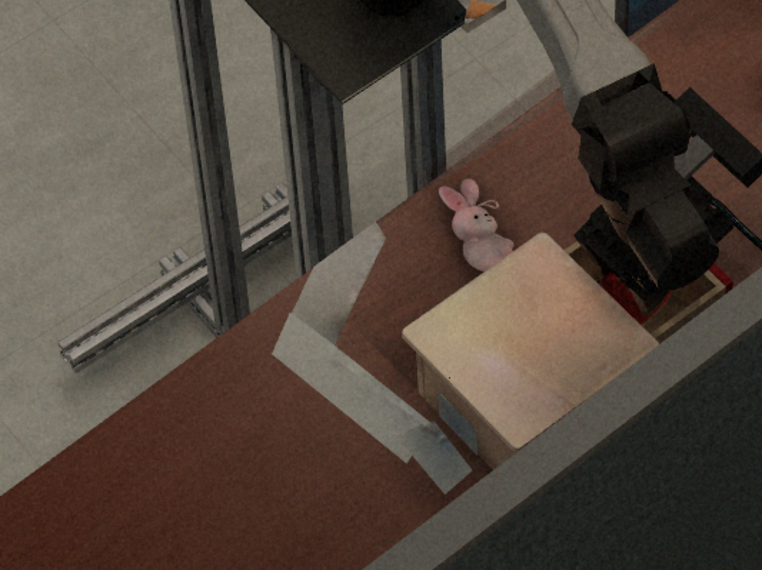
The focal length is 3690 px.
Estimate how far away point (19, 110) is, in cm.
421.8
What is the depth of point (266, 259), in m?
4.100
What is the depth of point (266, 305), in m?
3.180
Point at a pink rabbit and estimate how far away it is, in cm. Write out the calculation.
Location: (496, 246)
Opposite edges: (454, 232), (492, 217)
Size in the image = sqrt((492 - 454)^2 + (232 - 217)^2) = 41 px
True size: about 3.6 cm
Depth = focal length * true size / size in the image = 3690 * 3.6 / 41 = 324.0 cm
